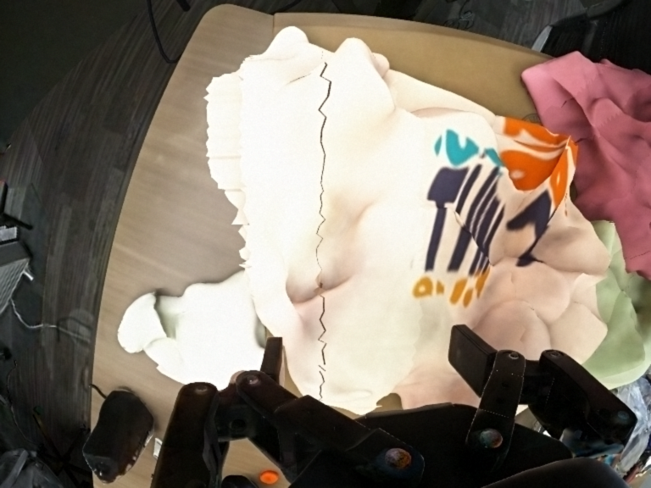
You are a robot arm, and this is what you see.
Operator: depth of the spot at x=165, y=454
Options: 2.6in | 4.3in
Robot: 2.6in
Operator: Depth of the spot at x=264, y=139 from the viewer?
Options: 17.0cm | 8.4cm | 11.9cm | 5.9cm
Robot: 17.0cm
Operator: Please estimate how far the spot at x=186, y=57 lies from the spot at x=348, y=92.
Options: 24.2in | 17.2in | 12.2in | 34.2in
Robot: 17.2in
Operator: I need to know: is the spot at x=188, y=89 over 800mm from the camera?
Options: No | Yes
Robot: No
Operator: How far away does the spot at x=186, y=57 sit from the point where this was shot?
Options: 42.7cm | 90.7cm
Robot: 42.7cm
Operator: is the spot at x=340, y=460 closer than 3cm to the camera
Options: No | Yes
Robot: No
